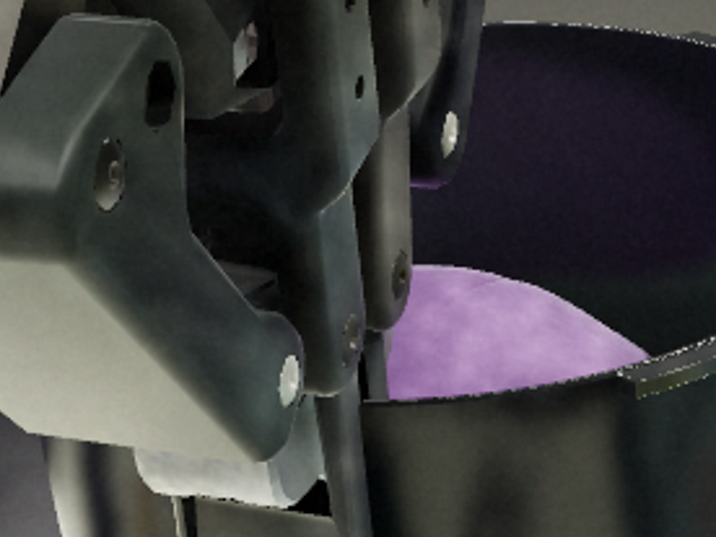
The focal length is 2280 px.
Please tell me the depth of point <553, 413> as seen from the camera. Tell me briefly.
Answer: From the viewpoint of this photo, point <553, 413> is 24.9cm away.
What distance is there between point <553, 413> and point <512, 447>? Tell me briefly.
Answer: distance from point <553, 413> to point <512, 447> is roughly 0.6cm
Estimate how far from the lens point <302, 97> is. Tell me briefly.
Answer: The picture puts point <302, 97> at a depth of 21.2cm.
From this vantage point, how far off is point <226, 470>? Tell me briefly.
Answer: The camera depth at point <226, 470> is 23.4cm.
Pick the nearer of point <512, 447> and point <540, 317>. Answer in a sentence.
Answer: Measured from the camera, the closer of point <512, 447> and point <540, 317> is point <512, 447>.
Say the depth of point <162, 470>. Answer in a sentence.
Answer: Seen from the camera, point <162, 470> lies at a depth of 23.7cm.
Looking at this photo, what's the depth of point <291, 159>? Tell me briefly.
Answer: The camera sees point <291, 159> at a depth of 21.7cm.
